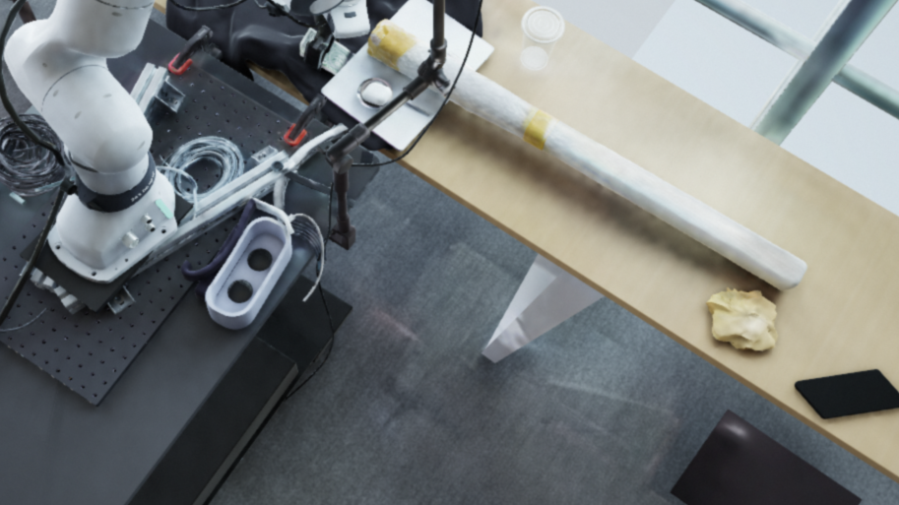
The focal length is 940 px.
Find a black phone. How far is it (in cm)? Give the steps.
Pixel: (843, 402)
Opposite edges: (806, 400), (894, 387)
Span in the image = √((894 - 806)² + (400 - 387)²) = 89 px
Actual span ≈ 16.4 cm
Depth = focal length × actual span / span in the image = 940 × 16.4 / 89 = 173.2 cm
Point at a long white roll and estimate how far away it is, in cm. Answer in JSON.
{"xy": [590, 157], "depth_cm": 172.3}
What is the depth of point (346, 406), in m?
2.33
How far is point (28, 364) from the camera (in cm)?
156.6
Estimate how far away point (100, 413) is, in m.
1.54
